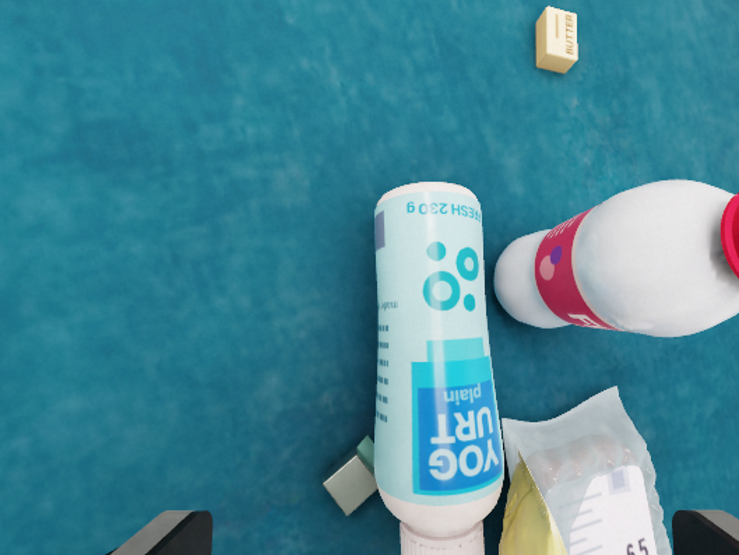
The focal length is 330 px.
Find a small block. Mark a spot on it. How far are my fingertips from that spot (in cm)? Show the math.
Where the fingertips would meet: at (440, 539), depth ≈ 6.6 cm
Small block: at (555, 32), depth ≈ 24.1 cm
Forward = object depth - fingertip depth = 24.1 - 6.6 = 17.5 cm
Right of the fingertips ≈ 9.9 cm
Down from the fingertips ≈ -23.3 cm
Straight-line distance = √(forward² + right² + down²) = √(17.5² + 9.9² + (-23.3)²) = 30.8 cm
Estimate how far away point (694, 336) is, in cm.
25.8
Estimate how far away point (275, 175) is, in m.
0.200
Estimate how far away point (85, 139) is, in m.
0.179
